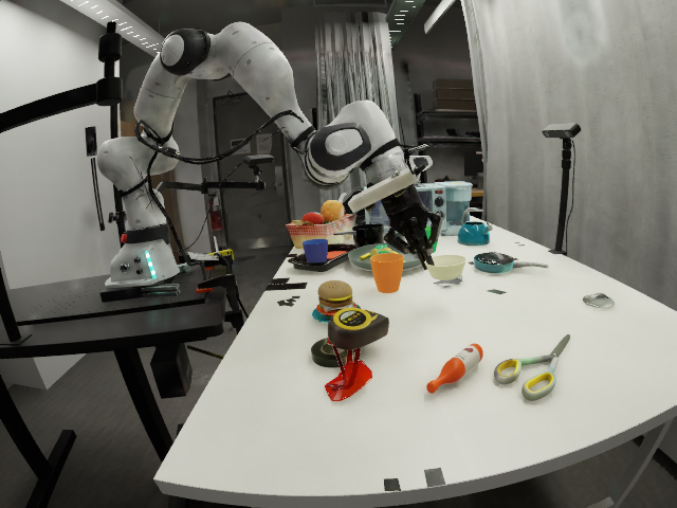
whats closer to the camera the pale yellow bowl seen at (451, 262) or the scissors seen at (553, 363)
A) the pale yellow bowl
B) the scissors
B) the scissors
Give me the range from the camera to the grey lid seen at (597, 297).
A) 19.0 centimetres
B) 32.8 centimetres
C) 11.0 centimetres
D) 56.9 centimetres
D) 56.9 centimetres
Depth of the teal kettle seen at (481, 234) from the viewer?
A) 204.2 centimetres
B) 111.5 centimetres
B) 111.5 centimetres
Tell me if the point at (544, 368) is nearer to the camera than 80 centimetres.
A) Yes
B) No
A) Yes
Where along the depth axis is the point at (544, 152), counting from the camera?
A) 89.6 centimetres
B) 254.7 centimetres
C) 151.1 centimetres
C) 151.1 centimetres
